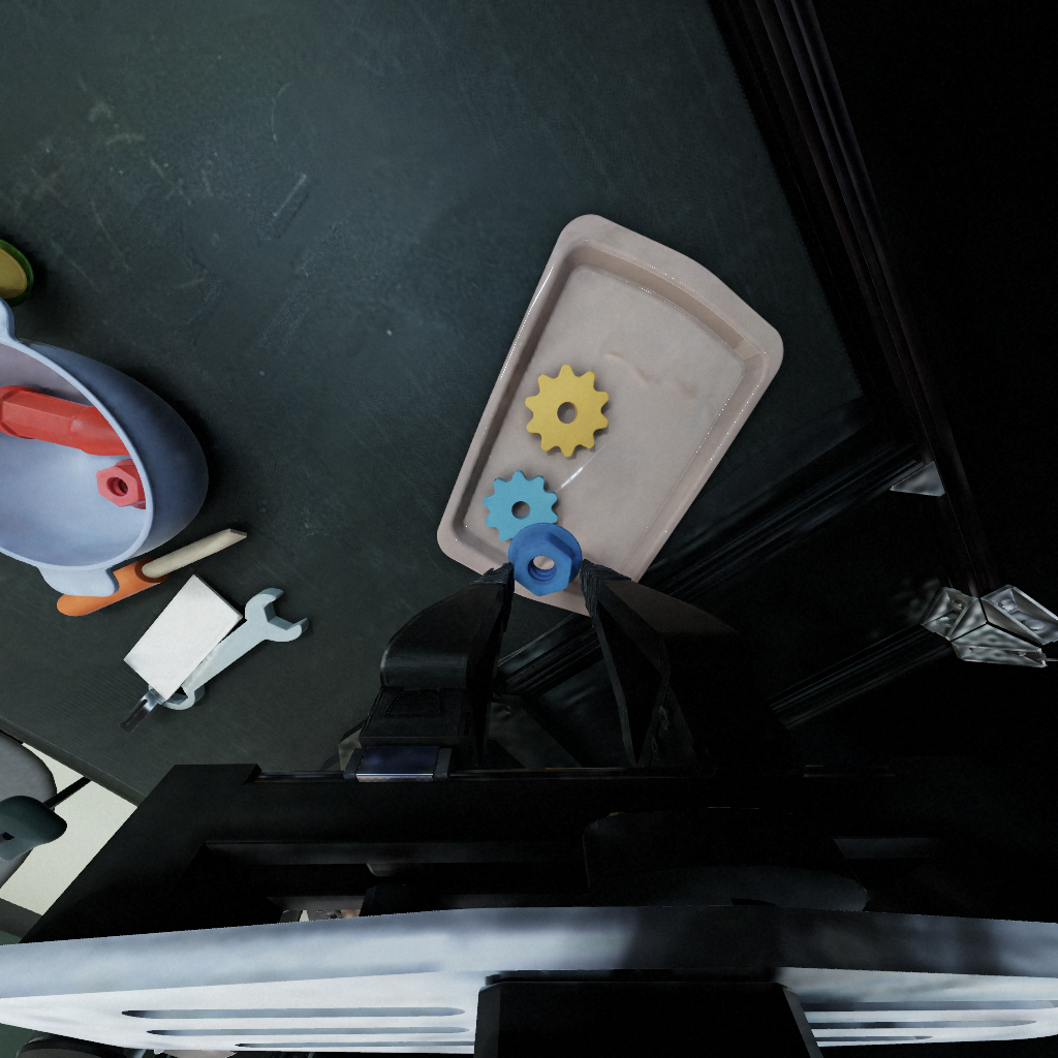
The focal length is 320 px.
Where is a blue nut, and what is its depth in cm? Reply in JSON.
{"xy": [540, 583], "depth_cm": 13.7}
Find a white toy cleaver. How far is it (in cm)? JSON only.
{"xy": [170, 657], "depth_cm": 25.3}
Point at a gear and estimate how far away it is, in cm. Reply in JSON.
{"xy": [512, 493], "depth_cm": 21.3}
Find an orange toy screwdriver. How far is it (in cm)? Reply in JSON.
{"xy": [132, 580], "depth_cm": 22.1}
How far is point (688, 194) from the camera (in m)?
0.171
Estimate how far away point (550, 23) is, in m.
0.150
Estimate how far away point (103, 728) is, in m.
0.293
